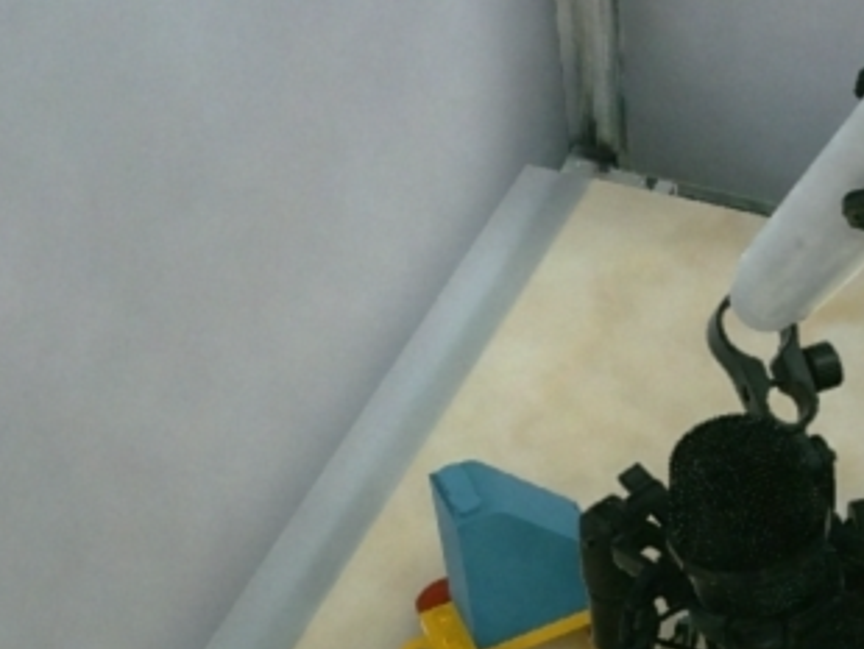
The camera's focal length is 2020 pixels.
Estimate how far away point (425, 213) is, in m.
1.05
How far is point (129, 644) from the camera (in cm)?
87.6
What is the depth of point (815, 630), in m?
0.62
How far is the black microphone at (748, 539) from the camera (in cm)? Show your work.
Real size ≈ 6.3 cm
Edge pixels: (748, 412), (748, 618)
Apparent size = 618 - 412 = 206 px
Distance = focal length · real size / apparent size = 2020 · 6.3 / 206 = 61.8 cm
